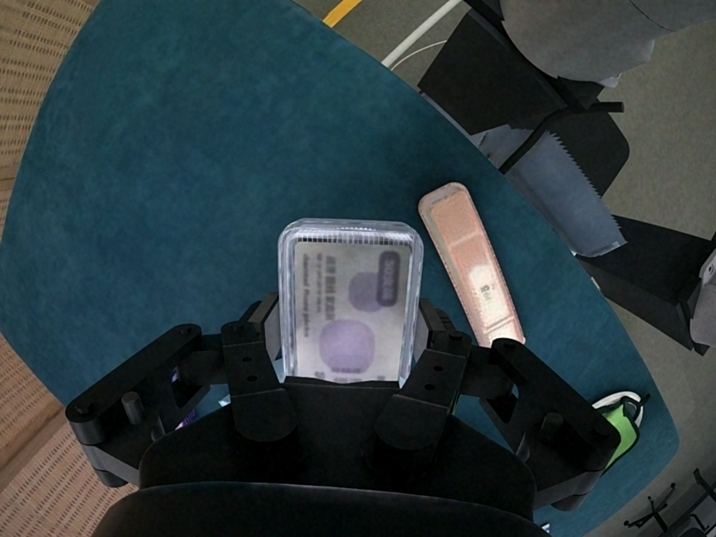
**From the camera, how far is the pink cutlery case @ (469,237)? Use a full sentence.**
The pink cutlery case @ (469,237) sits 293 mm from the camera.

**What's the camera depth reading for the point at (156,363)? Use a full sentence.**
From where the picture was taken, the point at (156,363) is about 81 mm away.

**I want to know how far the point at (40,196) is from the camera. Use a full sentence.**
The point at (40,196) has a depth from the camera of 298 mm.

**What's the front-to-back distance from the point at (210,483) to the point at (182,348), relative to the camera? Use a full sentence.**
The additional distance from the camera to the point at (182,348), beyond the point at (210,483), is 65 mm.

**Estimate how far from the lens the point at (55,335) is. Use a full sentence.**
From the lens, the point at (55,335) is about 355 mm away.

**What's the camera's distance to the point at (122,432)? Use a full sentence.**
Looking through the camera, the point at (122,432) is about 61 mm away.

**What's the range from the camera to the point at (55,272)? Use a full sentence.**
The camera is separated from the point at (55,272) by 327 mm.

